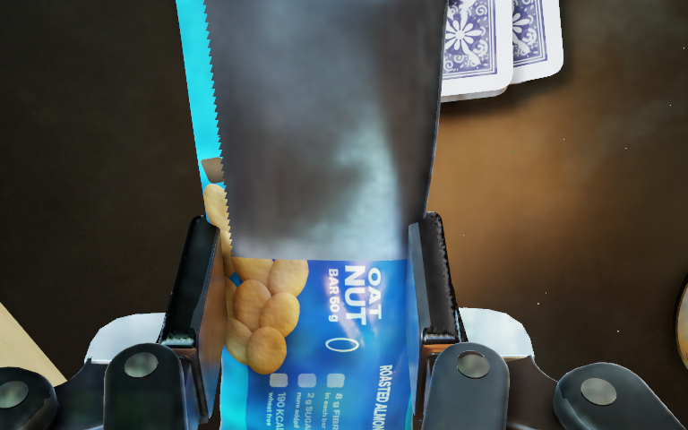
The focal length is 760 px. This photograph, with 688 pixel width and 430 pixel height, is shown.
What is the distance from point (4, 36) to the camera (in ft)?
0.700

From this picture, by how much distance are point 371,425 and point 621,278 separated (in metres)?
0.118

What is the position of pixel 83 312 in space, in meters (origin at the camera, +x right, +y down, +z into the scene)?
(-0.087, 0.033, 0.255)

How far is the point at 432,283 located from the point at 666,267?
143mm

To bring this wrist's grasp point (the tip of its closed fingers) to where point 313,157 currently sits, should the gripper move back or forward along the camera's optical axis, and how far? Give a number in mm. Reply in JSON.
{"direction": "back", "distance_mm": 21}

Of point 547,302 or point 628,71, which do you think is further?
point 547,302

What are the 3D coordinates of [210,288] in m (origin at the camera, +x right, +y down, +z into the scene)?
(-0.024, 0.014, 0.139)

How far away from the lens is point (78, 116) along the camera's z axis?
8.83 inches

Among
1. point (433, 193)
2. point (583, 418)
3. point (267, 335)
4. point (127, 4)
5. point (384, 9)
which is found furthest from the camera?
point (433, 193)

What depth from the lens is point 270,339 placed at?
0.527ft

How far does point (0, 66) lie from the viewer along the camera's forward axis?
0.713 feet

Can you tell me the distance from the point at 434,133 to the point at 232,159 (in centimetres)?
3.8

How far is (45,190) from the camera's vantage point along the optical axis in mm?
235

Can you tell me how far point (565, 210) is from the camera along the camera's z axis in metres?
0.238

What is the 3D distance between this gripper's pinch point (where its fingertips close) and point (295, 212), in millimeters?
18

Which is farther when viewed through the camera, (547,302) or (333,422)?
(547,302)

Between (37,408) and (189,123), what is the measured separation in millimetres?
126

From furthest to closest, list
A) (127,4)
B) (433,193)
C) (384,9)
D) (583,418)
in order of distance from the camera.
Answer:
(433,193), (127,4), (384,9), (583,418)

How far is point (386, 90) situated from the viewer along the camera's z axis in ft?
0.447

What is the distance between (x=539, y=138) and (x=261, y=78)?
0.118 metres

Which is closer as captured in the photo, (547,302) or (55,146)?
(55,146)

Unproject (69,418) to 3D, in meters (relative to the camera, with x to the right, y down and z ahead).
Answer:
(-0.042, 0.031, 0.117)

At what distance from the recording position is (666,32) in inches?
8.41

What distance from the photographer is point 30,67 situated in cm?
21.8

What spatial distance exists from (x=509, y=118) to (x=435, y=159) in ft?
0.081

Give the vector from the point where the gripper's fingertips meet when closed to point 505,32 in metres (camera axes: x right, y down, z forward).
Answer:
(0.049, -0.056, 0.042)

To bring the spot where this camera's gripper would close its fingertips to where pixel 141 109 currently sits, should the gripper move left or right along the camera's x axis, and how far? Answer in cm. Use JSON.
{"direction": "left", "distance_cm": 5.4}
